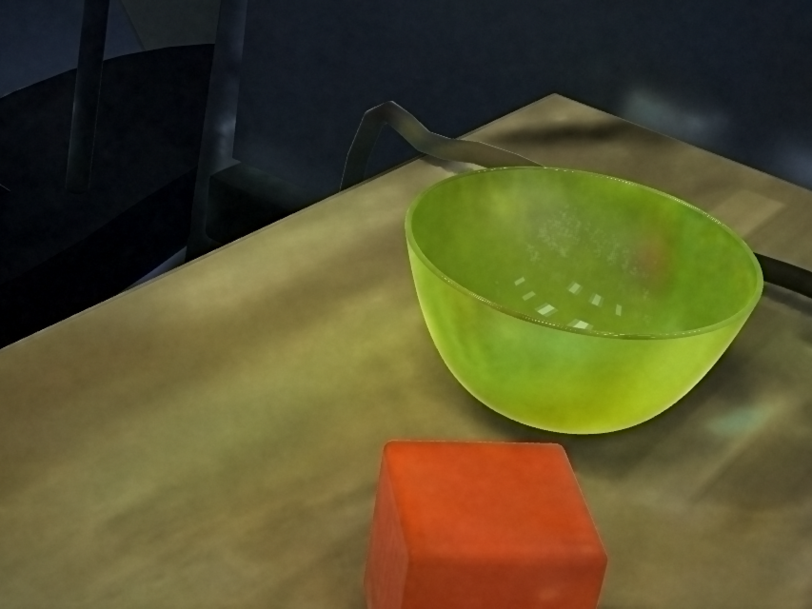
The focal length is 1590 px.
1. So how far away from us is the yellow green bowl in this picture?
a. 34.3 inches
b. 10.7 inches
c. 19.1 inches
c
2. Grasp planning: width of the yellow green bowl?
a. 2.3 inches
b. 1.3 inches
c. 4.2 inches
c
